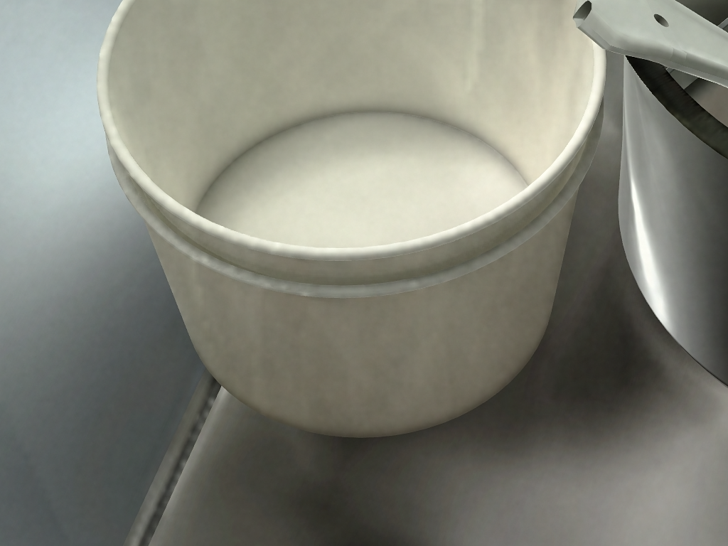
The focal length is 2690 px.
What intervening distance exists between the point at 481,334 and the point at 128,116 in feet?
0.384

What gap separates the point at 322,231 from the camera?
0.803 m

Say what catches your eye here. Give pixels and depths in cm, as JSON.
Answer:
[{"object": "white tub", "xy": [323, 384], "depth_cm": 75.5}]

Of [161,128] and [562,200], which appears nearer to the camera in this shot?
[562,200]

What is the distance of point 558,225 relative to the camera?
2.436 feet

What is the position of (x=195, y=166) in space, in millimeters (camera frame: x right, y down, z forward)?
(-51, -32, 808)

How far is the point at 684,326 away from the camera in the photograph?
0.776 metres

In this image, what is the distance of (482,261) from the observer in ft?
2.336

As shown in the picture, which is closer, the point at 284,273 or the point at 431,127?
the point at 284,273

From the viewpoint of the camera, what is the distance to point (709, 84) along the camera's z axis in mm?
859

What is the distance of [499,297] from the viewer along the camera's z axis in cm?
73.9

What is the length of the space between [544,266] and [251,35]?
0.121 metres

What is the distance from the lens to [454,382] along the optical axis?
76.5 cm

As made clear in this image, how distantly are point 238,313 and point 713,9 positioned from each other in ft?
0.664

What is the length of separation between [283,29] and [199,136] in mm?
41

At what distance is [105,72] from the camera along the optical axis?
2.432ft

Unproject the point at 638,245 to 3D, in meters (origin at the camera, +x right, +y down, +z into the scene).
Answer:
(0.081, -0.008, 0.787)

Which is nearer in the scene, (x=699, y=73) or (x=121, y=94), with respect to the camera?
(x=699, y=73)
